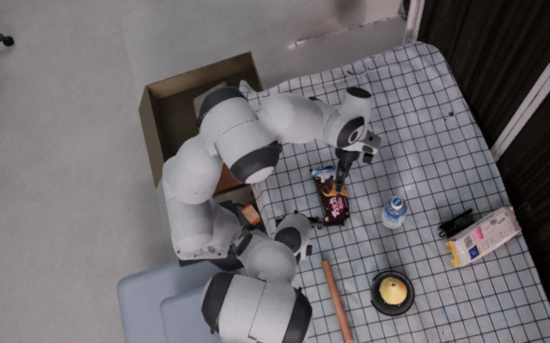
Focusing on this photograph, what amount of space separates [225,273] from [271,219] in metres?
0.665

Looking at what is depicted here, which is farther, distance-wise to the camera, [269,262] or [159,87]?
[159,87]

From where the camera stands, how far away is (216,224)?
4.847 ft

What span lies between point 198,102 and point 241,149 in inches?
49.46

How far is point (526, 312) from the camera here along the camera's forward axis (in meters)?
1.485

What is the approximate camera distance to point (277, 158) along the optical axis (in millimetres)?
1092

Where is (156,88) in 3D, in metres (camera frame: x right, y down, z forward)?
(-0.511, -0.359, 2.281)

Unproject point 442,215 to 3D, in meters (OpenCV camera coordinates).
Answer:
(0.509, 0.135, 1.605)

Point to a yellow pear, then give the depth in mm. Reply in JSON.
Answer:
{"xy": [394, 295], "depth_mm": 1441}

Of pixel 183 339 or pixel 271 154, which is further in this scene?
pixel 183 339

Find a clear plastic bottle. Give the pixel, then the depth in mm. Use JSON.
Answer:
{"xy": [389, 217], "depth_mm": 1490}

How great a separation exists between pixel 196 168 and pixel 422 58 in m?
1.017

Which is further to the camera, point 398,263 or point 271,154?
point 398,263

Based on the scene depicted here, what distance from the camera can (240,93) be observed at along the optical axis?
3.675 ft

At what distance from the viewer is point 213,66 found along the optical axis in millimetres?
2248

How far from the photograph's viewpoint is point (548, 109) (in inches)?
51.49

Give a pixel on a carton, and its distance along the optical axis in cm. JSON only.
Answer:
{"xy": [155, 159], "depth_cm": 221.0}

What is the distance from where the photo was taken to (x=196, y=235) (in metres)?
1.292

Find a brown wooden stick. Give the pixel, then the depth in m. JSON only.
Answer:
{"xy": [331, 279], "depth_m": 1.563}

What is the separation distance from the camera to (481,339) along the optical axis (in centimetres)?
148.0

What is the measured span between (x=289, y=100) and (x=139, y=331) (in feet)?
4.089
